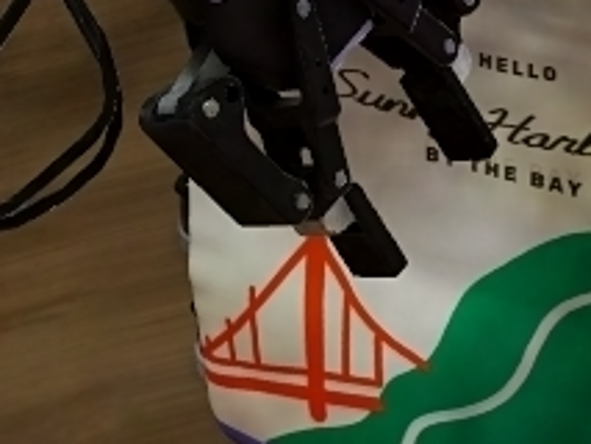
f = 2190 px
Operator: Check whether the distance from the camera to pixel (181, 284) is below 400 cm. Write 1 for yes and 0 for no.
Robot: 1
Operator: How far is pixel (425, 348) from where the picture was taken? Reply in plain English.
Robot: About 114 cm.
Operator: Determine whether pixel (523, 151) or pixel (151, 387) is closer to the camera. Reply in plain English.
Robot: Pixel (523, 151) is nearer.
